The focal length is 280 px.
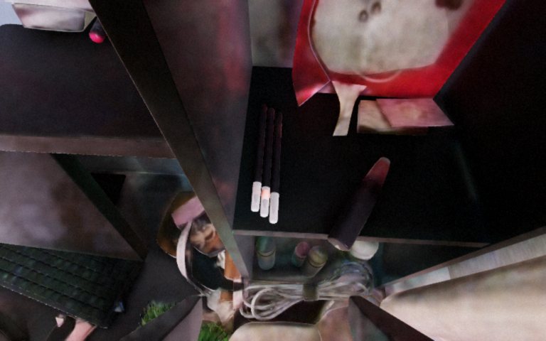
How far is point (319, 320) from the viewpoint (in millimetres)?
485

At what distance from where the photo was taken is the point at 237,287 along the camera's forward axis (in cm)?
50.8

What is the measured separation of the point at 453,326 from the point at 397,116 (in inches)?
8.66

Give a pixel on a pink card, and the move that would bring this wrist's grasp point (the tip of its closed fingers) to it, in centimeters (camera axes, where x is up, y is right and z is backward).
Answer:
[399, 111], offset (12.2, 14.9, -22.3)

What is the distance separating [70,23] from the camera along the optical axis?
0.166m

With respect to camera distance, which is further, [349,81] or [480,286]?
[349,81]

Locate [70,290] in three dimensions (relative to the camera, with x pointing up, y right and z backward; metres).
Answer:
(-0.228, -0.385, -0.528)

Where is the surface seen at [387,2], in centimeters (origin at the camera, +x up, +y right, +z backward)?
(15.3, 10.4, -25.3)

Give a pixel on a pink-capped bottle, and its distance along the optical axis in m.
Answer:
(296, 257), 0.513 m

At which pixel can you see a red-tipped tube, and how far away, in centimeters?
[352,215], 25.3 centimeters

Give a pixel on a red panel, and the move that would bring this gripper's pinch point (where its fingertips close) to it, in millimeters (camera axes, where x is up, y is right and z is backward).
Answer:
(306, 72), offset (155, 34, -186)

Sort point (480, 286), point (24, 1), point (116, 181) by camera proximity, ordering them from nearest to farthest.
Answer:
point (24, 1)
point (480, 286)
point (116, 181)

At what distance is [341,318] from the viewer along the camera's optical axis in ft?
1.485

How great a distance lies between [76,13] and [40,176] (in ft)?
0.762

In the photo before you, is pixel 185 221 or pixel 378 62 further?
pixel 185 221

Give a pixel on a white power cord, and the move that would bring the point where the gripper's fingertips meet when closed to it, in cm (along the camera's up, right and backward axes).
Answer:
[305, 290], offset (-16.4, 5.7, -39.3)

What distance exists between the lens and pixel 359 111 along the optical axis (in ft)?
1.092

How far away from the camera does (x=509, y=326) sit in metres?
0.199

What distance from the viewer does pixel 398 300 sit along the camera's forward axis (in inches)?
14.14

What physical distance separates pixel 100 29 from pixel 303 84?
18.9cm

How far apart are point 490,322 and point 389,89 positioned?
254 millimetres

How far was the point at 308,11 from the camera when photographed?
0.818 ft
